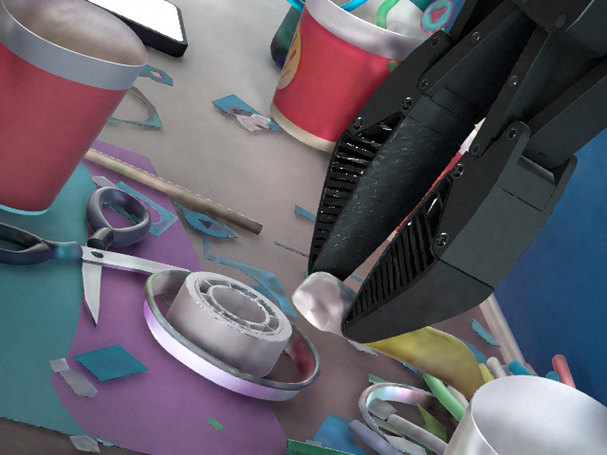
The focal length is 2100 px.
please estimate depth for the long thin stick at x=229, y=214
A: 105.3 centimetres
B: 53.1 centimetres
C: 13.5 centimetres
D: 26.8 centimetres
A
Pick the nearer of point x=470, y=188 and the thin ring at x=160, y=325.
A: point x=470, y=188
B: the thin ring at x=160, y=325
A
does the camera sit more than 180 centimetres from the scissors at x=90, y=282
A: No
B: Yes
A
I need to know if point x=179, y=229 is closer than 200 centimetres to the camera.
A: Yes
B: No
A
I'm trying to figure out how much farther back point x=145, y=302 is than point x=504, y=203. Any idea?
A: 40.3 centimetres
B: 23.7 centimetres
B
Tell me by how much point x=451, y=12 is farther from the camera than point x=108, y=371.
A: 35.8 centimetres
B: 137.1 centimetres
C: 70.0 centimetres
D: 18.3 centimetres
A
What is the distance between the camera and point x=451, y=445?
A: 20.4 centimetres
B: 44.0 centimetres
C: 30.0 centimetres
D: 64.6 centimetres
D
